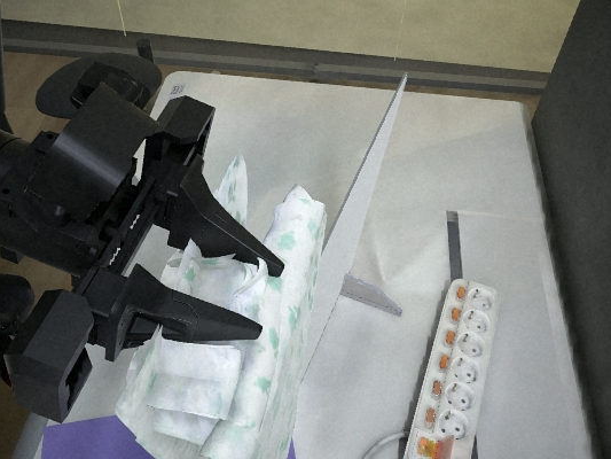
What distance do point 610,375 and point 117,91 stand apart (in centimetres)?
76.6

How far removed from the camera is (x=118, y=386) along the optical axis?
0.82 meters

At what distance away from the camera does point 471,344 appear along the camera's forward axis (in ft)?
2.80

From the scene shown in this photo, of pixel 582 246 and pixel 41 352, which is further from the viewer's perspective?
pixel 582 246

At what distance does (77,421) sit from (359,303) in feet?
1.44

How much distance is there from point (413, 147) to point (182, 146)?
2.801ft

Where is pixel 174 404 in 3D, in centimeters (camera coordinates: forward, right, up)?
(29.4, -6.6, -8.8)

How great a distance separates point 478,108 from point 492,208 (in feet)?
0.92

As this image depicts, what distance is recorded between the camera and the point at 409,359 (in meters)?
0.86

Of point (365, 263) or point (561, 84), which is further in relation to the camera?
point (561, 84)

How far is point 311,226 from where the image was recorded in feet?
1.24

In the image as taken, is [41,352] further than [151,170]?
No

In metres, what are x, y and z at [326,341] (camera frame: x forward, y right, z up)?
(0.875, 0.031, -0.167)

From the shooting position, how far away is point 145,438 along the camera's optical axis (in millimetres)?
305

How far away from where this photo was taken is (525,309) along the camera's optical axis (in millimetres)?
925

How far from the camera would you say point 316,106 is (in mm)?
1223

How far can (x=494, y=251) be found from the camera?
99.5 centimetres

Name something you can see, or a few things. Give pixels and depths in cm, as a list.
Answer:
- clear divider panel (369,297): 90.2 cm
- white power strip (459,368): 82.7 cm
